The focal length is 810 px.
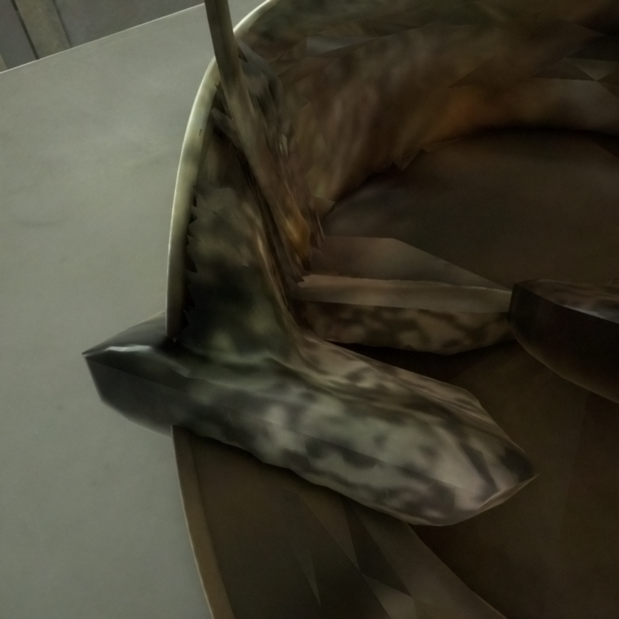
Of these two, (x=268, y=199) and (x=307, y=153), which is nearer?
(x=268, y=199)

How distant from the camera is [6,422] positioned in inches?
12.63

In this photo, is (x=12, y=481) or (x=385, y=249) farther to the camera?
(x=385, y=249)

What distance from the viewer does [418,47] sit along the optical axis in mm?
349

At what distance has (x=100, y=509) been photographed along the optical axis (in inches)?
11.55

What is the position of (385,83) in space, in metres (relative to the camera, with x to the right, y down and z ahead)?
(0.033, -0.098, 0.350)

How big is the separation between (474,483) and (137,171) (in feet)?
0.908

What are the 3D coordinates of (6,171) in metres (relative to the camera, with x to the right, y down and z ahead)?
(-0.156, -0.071, 0.416)

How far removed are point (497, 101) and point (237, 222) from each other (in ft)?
0.625

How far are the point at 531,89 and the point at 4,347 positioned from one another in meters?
0.260

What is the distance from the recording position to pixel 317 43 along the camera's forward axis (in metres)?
0.319

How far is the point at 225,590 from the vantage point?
192mm

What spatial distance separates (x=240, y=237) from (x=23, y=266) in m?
0.179

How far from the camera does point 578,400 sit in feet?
0.964

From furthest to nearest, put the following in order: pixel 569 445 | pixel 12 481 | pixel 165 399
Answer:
pixel 12 481 > pixel 569 445 > pixel 165 399

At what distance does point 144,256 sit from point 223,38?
16.8 cm

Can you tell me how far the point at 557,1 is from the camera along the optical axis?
1.195 ft

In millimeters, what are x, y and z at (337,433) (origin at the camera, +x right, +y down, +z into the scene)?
(6, 29, 187)

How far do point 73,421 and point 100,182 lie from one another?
13.7cm

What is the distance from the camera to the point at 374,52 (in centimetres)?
34.0

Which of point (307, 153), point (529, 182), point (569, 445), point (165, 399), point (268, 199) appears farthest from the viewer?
point (529, 182)

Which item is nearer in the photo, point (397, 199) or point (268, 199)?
point (268, 199)

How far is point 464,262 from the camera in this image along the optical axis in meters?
0.340
